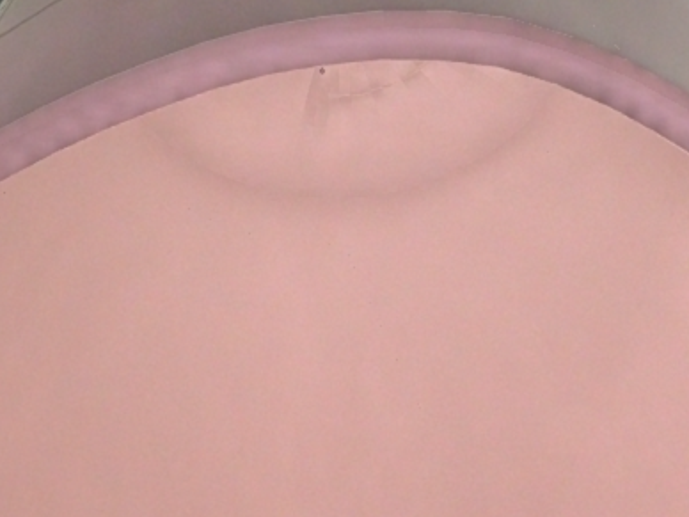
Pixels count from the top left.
Q: how far the point at [32, 123] from the white paper cup @ [434, 441]
a. 47 mm b. 71 mm c. 32 mm
A: b.
Q: depth of the point at [666, 354]
a. 260 mm b. 132 mm
A: b.
Q: Quick one: depth of the point at [237, 139]?
a. 167 mm b. 55 mm c. 96 mm
A: a.
Q: Do you think the point at [32, 123] or the white paper cup @ [434, 441] is closer to the camera?
a. the white paper cup @ [434, 441] b. the point at [32, 123]
A: b.
